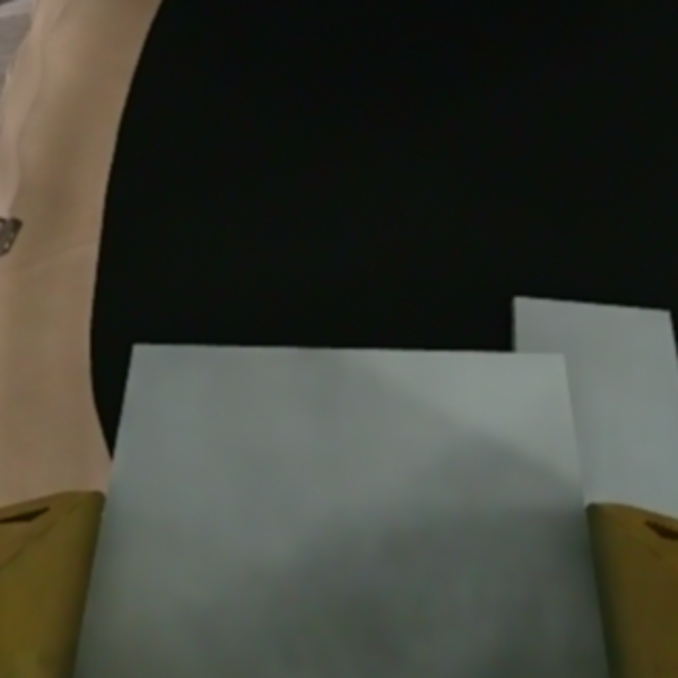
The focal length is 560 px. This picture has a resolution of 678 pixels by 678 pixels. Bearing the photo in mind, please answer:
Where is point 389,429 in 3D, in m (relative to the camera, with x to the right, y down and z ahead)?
(0.009, 0.015, 0.095)

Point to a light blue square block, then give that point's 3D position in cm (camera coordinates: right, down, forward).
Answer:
(279,512), at (-0.9, 2.7, 9.1)

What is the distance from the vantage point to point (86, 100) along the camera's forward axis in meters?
0.223

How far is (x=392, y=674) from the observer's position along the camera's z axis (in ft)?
0.275

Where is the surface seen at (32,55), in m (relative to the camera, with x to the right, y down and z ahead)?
(-0.111, -0.104, 0.196)

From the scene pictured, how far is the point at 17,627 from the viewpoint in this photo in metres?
0.071

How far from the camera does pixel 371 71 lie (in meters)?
0.228

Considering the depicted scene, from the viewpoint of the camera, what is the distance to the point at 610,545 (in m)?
0.086

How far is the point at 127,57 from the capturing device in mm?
231

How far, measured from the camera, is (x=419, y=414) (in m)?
0.096

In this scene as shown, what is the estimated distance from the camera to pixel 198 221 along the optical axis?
0.199 metres
